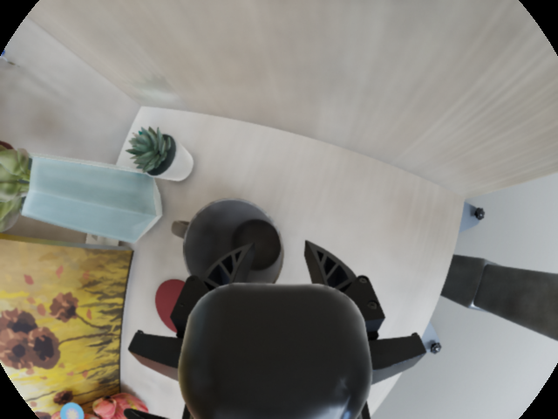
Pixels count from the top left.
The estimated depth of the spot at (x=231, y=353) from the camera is 0.9 inches.
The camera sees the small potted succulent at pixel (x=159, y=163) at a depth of 9.0 inches.
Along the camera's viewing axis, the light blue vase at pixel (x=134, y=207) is 8.6 inches out.
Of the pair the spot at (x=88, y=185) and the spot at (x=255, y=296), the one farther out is the spot at (x=88, y=185).
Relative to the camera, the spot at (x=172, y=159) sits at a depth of 9.4 inches.
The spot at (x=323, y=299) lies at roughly 1.3 inches from the camera.
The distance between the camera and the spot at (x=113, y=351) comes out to 10.5 inches.
